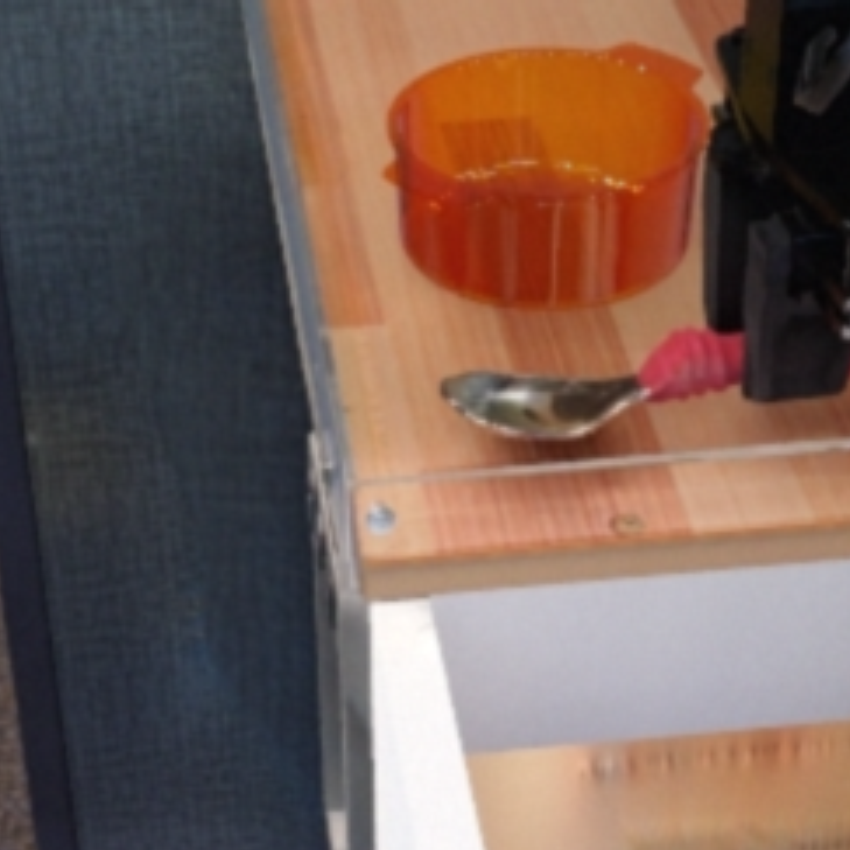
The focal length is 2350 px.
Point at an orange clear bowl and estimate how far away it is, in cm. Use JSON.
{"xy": [575, 148], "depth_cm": 67.6}
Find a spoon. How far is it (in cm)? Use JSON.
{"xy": [585, 407], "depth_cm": 56.5}
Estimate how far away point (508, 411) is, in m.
0.567
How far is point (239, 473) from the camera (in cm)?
101.0
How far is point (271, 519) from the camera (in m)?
1.025
